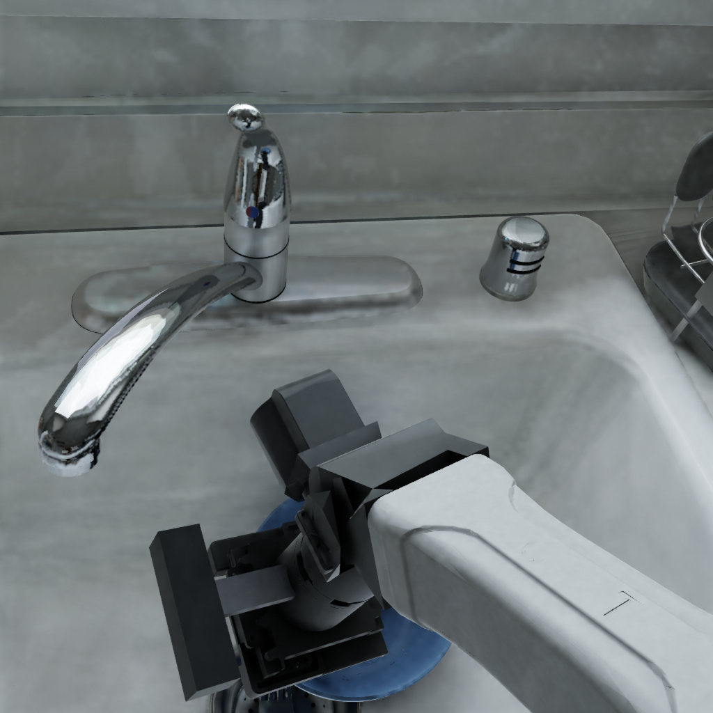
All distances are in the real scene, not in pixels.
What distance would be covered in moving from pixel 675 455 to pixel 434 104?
1.072 feet

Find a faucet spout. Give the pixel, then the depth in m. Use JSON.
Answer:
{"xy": [111, 368], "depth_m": 0.340}

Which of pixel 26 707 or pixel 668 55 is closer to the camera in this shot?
pixel 26 707

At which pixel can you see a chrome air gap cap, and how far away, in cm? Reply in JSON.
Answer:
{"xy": [514, 275], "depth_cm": 59.3}

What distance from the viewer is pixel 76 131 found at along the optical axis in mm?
572

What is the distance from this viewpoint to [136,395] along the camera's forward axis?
55.0cm

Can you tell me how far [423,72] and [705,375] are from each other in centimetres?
32.1

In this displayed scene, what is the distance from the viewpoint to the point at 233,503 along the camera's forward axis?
2.151ft

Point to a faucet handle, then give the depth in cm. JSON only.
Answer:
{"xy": [246, 179], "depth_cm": 48.2}

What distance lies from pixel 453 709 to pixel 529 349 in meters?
0.28

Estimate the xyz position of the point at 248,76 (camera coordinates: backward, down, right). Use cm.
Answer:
(-58.4, -21.0, -8.2)

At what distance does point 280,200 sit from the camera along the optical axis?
49.5cm

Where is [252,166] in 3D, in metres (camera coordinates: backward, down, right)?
(-0.478, -0.117, -0.064)

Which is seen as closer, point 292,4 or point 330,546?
point 330,546

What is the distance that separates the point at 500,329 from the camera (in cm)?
59.1

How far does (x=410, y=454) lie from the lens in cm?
36.5

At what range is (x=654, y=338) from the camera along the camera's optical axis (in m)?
0.59

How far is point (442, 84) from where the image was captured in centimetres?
62.1

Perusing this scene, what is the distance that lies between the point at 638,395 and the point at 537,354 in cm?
8.0

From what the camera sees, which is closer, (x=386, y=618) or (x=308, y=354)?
(x=308, y=354)
